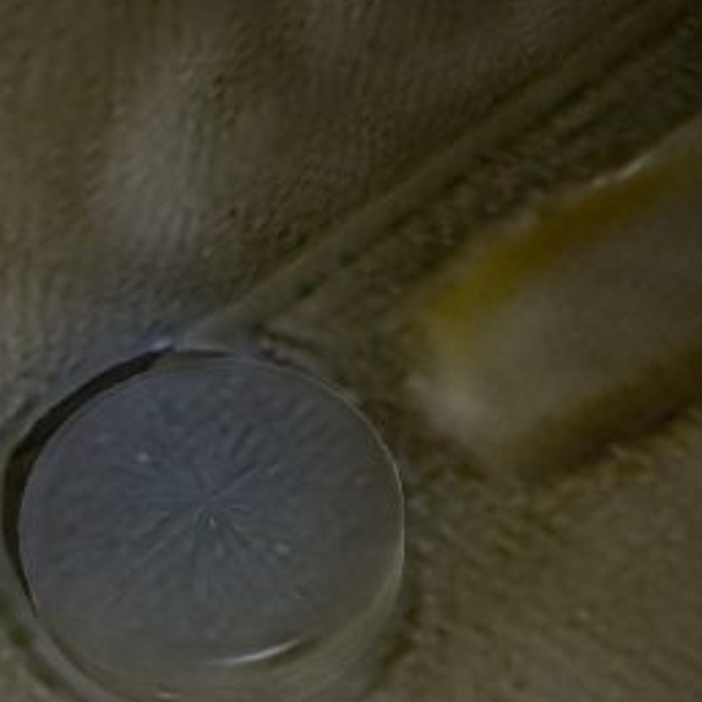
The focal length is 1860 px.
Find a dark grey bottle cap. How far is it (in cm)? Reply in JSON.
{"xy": [263, 547], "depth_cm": 14.3}
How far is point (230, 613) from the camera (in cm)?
14.0
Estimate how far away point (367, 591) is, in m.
0.141
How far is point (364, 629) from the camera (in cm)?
14.3
